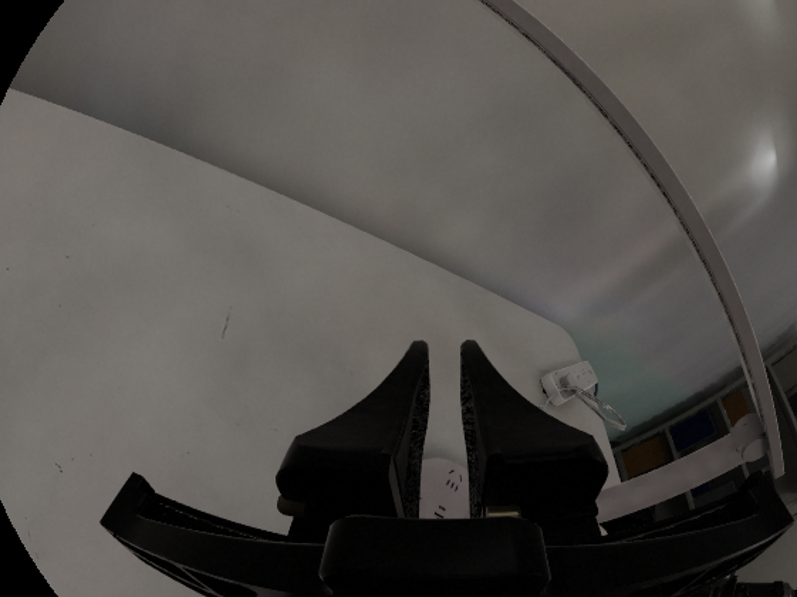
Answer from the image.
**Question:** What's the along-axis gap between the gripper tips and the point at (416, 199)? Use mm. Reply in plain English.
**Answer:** Along the gripper's pointing direction, the point at (416, 199) lies ahead of the fingertips by 444 millimeters.

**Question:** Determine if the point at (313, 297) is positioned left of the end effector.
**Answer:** Yes

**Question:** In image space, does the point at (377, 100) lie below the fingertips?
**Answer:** No.

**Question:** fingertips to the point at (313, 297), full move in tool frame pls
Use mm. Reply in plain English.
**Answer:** Measured from the fingertips in the gripper's frame, the point at (313, 297) lies 163 millimeters to the left, 86 millimeters down and 254 millimeters forward.

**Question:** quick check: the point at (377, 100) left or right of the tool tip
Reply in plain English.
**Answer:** Aligning the TCP with the point at (377, 100) requires a shift to the left.

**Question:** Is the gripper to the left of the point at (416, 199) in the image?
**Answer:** No

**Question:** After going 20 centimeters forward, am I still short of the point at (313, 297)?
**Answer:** Yes

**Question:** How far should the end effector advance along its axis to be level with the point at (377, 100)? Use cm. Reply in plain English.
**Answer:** The approach-axis offset between the TCP and the point at (377, 100) is 36.4 centimeters.

